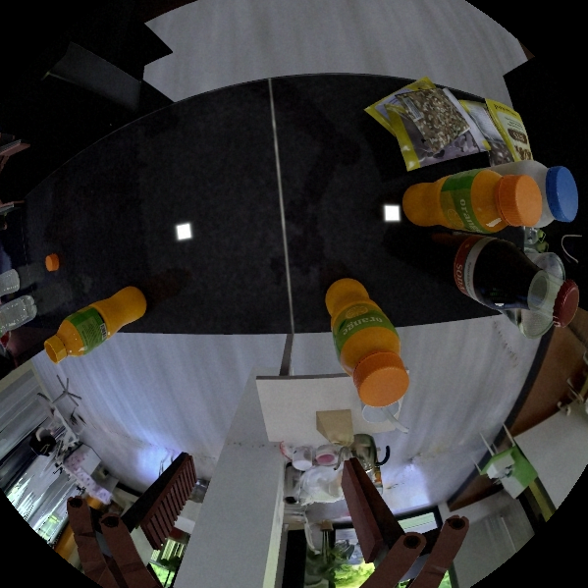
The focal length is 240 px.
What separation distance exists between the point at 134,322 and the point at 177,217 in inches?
6.99

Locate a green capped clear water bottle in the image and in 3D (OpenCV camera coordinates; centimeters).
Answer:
(19, 313), at (-60.5, 4.2, 26.5)

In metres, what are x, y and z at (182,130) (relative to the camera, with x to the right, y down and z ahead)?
(-0.136, -0.203, 0.221)

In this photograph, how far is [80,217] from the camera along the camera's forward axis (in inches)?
10.19

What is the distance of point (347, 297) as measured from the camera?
203 mm

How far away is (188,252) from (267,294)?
11.0cm

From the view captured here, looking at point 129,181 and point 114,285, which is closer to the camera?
point 129,181

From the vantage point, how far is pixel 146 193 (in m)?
0.248

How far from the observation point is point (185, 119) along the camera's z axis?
217mm

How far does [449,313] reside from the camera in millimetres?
272

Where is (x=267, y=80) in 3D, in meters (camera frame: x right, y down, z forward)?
(-0.029, -0.253, 0.199)

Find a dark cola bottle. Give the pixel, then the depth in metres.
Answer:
(481, 277), 0.133 metres

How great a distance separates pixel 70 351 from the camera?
15.9 cm

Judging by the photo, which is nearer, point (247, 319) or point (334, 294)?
point (334, 294)

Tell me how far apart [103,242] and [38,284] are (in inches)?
11.17

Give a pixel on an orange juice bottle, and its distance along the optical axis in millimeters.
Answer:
[127,309], 249 millimeters

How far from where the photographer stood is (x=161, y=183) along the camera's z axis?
243 millimetres

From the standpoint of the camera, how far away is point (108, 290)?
29.3 centimetres

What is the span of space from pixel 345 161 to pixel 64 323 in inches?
13.66
